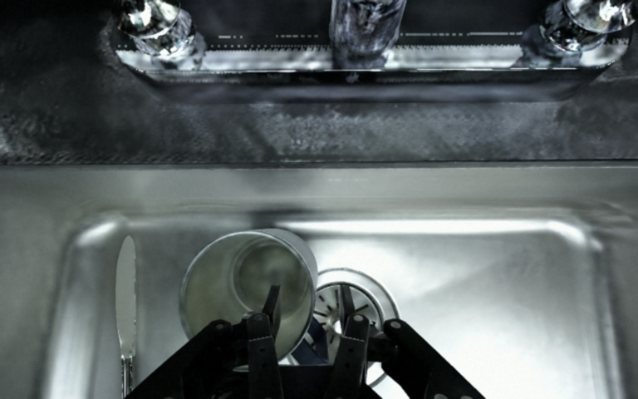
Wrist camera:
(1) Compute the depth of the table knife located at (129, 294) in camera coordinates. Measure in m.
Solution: 0.272 m
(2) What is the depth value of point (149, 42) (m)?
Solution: 0.126 m
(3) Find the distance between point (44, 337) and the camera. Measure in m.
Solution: 0.248 m
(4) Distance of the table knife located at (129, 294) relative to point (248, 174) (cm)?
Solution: 20.5 cm
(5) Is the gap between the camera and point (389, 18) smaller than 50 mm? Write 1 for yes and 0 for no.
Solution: 0
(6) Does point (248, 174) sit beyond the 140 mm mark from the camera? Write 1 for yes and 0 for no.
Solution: 1
